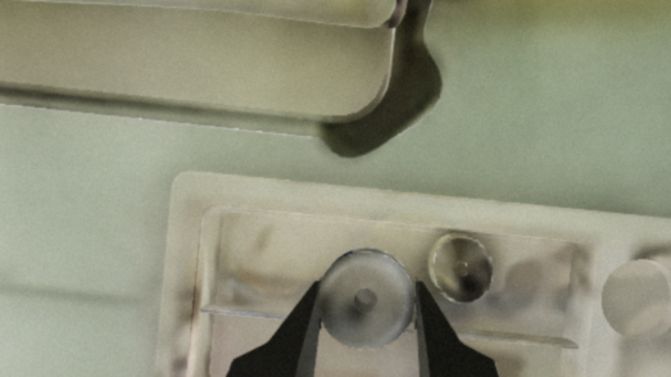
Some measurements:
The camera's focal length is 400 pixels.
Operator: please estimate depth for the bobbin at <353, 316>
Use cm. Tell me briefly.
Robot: The depth is 10.1 centimeters.
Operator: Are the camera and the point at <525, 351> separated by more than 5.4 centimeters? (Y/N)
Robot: Y
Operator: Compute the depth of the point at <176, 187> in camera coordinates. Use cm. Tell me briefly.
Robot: Maybe 14.1 centimeters.
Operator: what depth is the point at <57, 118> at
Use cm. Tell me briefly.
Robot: Roughly 14.8 centimeters from the viewpoint.
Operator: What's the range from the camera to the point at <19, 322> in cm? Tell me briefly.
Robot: About 14.6 centimeters.
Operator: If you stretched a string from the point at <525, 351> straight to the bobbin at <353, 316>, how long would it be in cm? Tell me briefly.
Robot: They're about 7.9 centimeters apart.
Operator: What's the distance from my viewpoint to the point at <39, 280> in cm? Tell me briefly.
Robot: The depth is 14.6 centimeters.
